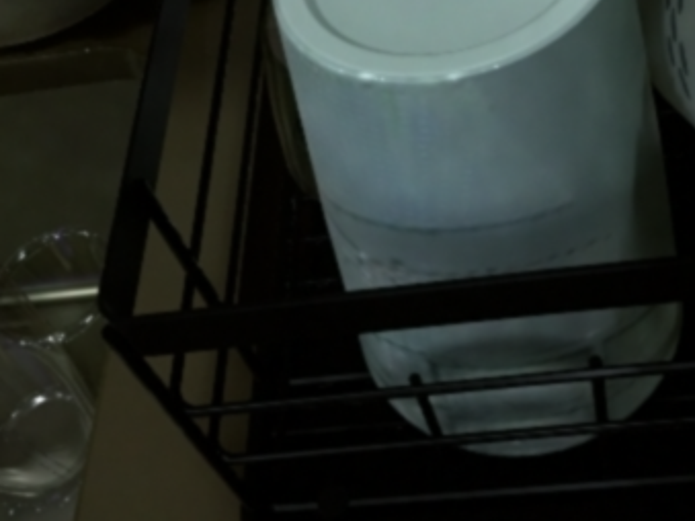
Going by depth from the camera, is the black dish rack at pixel (335, 464) the nearer one relative to the light blue cup at pixel (417, 89)? Reply YES or NO. NO.
camera to the spot at pixel (117, 103) distance pls
(Unit: centimetres) A rough figure will do. Don't use digits. Forty-nine centimetres.
How far away does the spot at pixel (564, 318) sit from the point where this was shot (centimetres)? A rough figure will do. Don't use digits. Twenty-three centimetres.
What depth does the camera see the spot at pixel (162, 259) at (centimetres)? A rough figure will do. Don't use digits. Thirty-seven centimetres.
How much is the distance from the spot at pixel (185, 298) to the light blue cup at pixel (417, 89) (centimetres)? A rough figure will do. Don't use digits. Ten centimetres.
Guess how far the spot at pixel (597, 343) is from the lens. (Unit: centimetres) A rough figure will do. Don't use digits. Twenty-four centimetres.
Now determine: the spot at pixel (636, 195) or the spot at pixel (185, 298), which is farther from the camera? The spot at pixel (185, 298).
